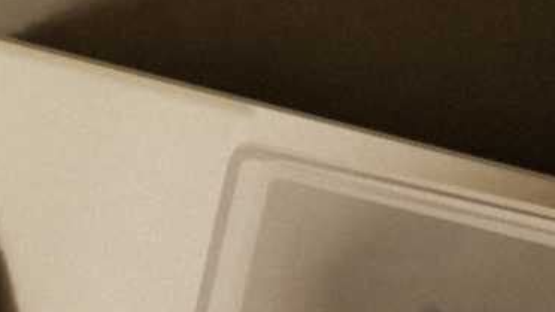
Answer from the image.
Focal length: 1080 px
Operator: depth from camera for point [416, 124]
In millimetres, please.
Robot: roughly 980 millimeters
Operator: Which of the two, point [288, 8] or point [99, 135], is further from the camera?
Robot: point [288, 8]
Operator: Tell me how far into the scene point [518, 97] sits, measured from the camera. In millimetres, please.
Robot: roughly 978 millimeters
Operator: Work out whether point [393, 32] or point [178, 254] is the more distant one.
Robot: point [393, 32]
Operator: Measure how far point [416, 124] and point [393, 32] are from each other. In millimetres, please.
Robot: roughly 85 millimeters
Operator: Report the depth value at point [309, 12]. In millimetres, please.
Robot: roughly 971 millimeters
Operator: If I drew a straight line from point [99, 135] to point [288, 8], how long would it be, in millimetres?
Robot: roughly 745 millimeters
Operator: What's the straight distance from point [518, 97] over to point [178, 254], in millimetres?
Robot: roughly 778 millimeters
